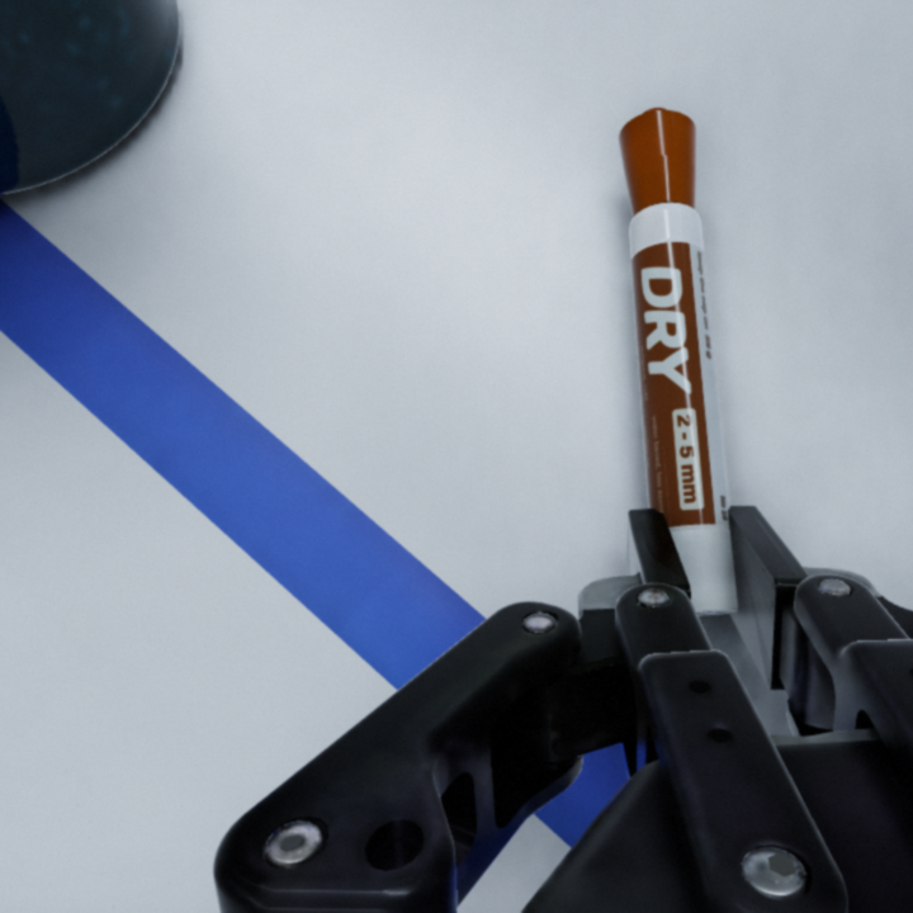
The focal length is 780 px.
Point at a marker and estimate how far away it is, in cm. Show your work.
Pixel: (682, 280)
Edge pixels: (641, 413), (720, 405)
Span in the image = √((720 − 641)² + (413 − 405)²) = 79 px
Physical span ≈ 1.7 cm
Depth = focal length × physical span ÷ span in the image = 780 × 1.7 ÷ 79 = 16.8 cm
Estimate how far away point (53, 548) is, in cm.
17.9
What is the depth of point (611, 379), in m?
0.19
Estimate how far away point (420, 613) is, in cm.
17.6
